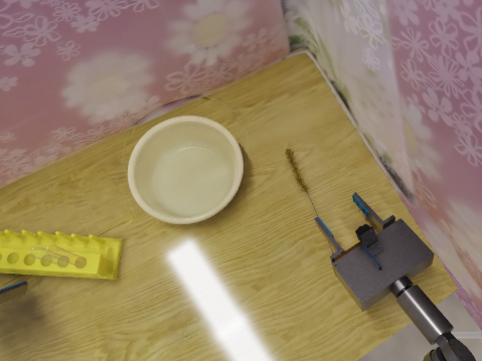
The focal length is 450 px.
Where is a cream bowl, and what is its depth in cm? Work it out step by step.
Pixel: (194, 168)
Edges: (128, 169), (243, 169)
Size in the image = 243 - 128 = 115 px
Physical size ~ 22.8 cm
Depth = focal length * physical size / size in the image = 450 * 22.8 / 115 = 89.2 cm
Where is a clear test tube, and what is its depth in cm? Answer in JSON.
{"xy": [54, 252], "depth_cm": 75.7}
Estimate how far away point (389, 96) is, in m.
0.756
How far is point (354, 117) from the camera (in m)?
1.023
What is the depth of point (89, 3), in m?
0.697
